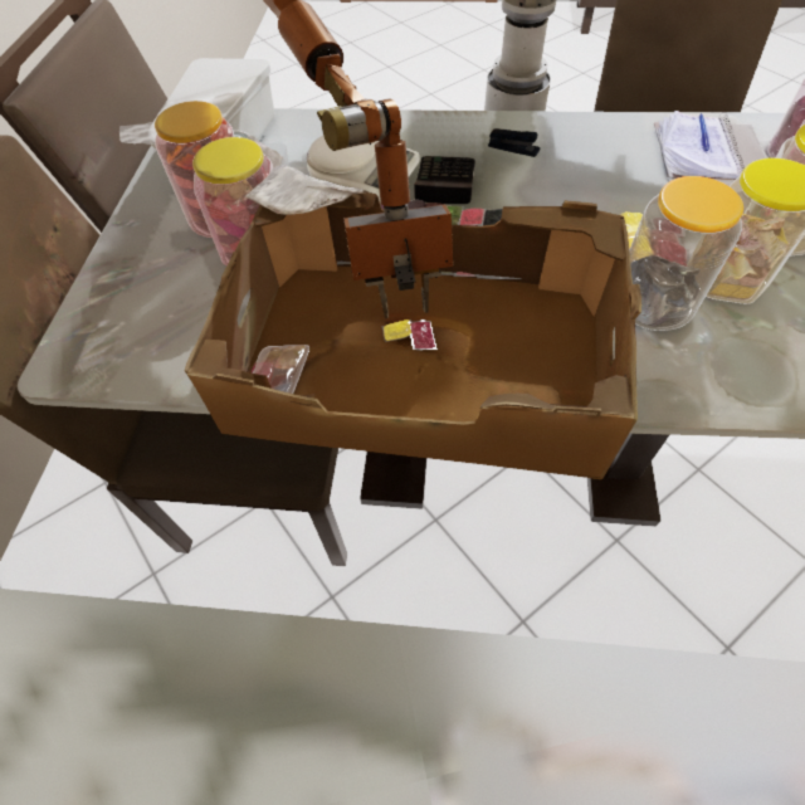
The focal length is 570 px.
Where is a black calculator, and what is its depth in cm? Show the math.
Location: (440, 181)
Endpoints: (416, 178), (472, 181)
Apparent span = √((472 - 416)² + (181 - 178)²) = 56 px
True span ≈ 11.7 cm
Distance = focal length × true span / apparent span = 570 × 11.7 / 56 = 119.1 cm
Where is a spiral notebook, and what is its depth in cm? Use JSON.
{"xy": [681, 136], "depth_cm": 126.2}
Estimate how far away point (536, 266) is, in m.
1.01
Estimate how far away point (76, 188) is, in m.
1.16
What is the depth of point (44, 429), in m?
1.03
